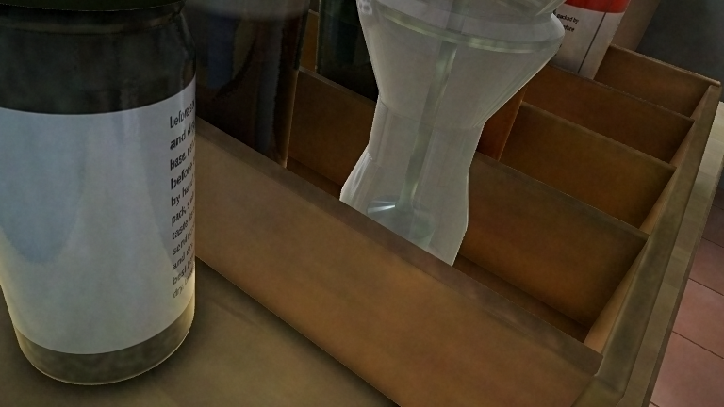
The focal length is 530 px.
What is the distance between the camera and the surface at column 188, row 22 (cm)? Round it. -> 15 cm
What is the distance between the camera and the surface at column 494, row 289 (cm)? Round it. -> 19 cm
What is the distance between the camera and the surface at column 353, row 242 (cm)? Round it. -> 13 cm
